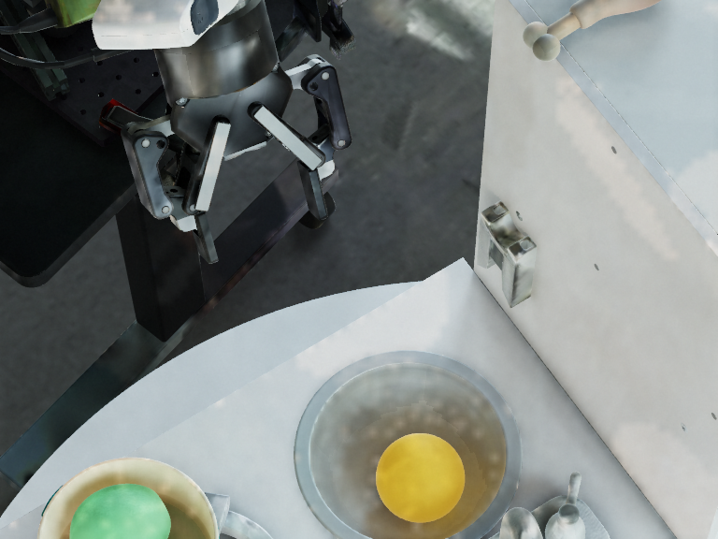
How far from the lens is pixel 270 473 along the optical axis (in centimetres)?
172.7

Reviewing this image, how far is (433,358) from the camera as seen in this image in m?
1.77

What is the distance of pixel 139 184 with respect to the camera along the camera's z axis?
151.0 centimetres

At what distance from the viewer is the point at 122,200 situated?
228.3 cm

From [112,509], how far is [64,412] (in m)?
1.33

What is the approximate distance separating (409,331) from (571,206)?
266 mm

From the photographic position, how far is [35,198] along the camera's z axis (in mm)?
2270

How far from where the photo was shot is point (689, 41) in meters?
1.45

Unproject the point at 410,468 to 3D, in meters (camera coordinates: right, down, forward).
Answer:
(0.038, 0.144, 1.725)

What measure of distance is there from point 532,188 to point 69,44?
2.802ft

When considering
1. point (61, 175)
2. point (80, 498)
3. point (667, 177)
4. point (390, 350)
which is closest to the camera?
point (667, 177)

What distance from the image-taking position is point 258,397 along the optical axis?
1755 millimetres

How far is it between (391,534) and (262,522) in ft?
0.35

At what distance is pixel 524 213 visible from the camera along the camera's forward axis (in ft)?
5.37

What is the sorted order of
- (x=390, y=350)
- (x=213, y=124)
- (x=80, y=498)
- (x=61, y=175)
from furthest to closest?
(x=61, y=175) → (x=390, y=350) → (x=80, y=498) → (x=213, y=124)

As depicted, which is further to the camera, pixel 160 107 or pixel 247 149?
pixel 160 107

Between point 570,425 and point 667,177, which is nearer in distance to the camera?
point 667,177

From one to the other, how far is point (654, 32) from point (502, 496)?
0.41m

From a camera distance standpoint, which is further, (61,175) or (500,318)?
(61,175)

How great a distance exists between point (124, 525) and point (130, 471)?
51mm

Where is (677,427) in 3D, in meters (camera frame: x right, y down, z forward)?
(0.212, 0.105, 1.585)

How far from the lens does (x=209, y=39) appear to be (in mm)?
1453

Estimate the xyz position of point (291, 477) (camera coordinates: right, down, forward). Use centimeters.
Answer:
(-4.9, 15.1, 172.5)
